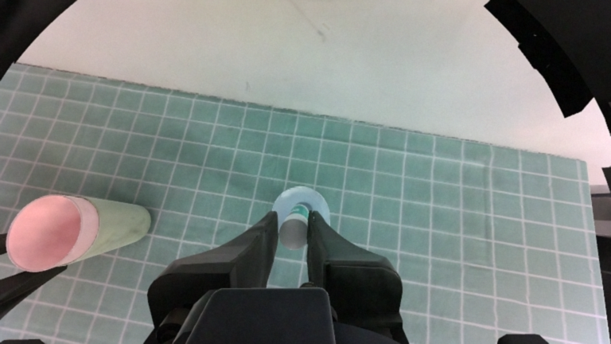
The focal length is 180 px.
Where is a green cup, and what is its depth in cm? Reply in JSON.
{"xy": [114, 226], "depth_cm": 22.2}
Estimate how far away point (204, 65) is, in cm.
25.6
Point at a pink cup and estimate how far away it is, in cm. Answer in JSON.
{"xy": [69, 228], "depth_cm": 23.0}
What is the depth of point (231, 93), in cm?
31.4
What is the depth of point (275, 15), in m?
0.168
